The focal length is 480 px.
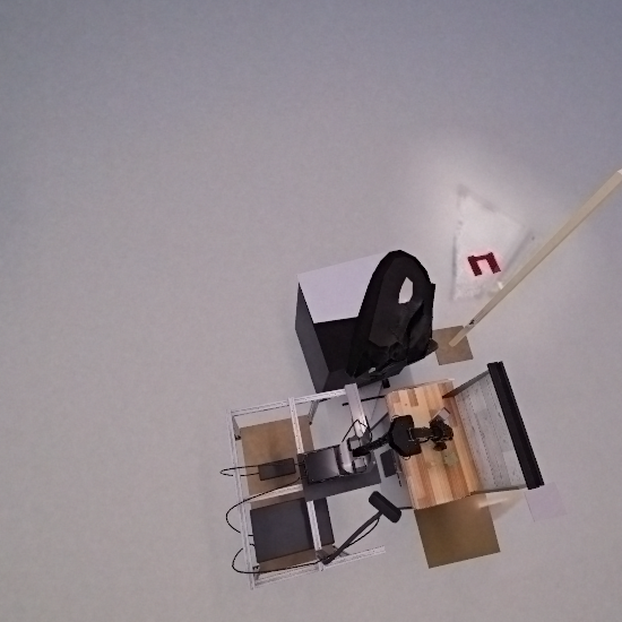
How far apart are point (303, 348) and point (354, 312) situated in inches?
18.03

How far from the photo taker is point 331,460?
147.8 cm

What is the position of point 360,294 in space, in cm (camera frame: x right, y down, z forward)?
(19.4, -6.3, 185.4)

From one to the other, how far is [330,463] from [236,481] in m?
0.30

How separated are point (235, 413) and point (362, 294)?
0.65m

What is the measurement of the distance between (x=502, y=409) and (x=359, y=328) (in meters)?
0.64

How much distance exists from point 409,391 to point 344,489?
40.3cm

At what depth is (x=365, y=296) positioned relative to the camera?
1.84 m

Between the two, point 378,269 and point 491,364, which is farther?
point 378,269

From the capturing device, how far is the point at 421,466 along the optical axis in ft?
5.12

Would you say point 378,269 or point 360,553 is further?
point 378,269

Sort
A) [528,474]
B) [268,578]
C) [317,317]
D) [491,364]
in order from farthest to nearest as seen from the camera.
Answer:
[317,317]
[268,578]
[491,364]
[528,474]

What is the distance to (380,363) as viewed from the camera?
1.71m

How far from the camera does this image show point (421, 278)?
1.87 meters

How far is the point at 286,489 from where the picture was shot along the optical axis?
1.52 metres

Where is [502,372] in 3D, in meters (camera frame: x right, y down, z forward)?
(0.539, 0.173, 1.292)

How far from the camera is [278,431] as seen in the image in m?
1.94

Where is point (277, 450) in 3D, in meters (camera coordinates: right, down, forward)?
(-0.129, 0.558, 1.912)

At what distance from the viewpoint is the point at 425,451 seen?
1.58m

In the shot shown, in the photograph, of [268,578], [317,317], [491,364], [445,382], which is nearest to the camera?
[491,364]

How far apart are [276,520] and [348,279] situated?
0.90 m

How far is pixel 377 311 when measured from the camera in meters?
1.77

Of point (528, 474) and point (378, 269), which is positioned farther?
point (378, 269)
